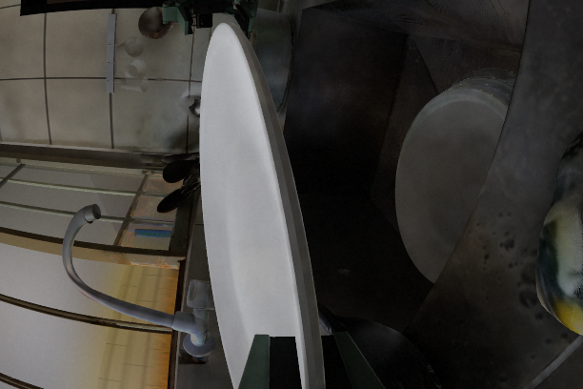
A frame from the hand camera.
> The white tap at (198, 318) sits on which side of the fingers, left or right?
left
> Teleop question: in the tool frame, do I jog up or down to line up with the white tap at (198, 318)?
down
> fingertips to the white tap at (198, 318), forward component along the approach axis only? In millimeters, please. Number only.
301
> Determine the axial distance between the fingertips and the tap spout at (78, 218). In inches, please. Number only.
10.1
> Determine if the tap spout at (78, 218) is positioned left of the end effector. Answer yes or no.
Yes
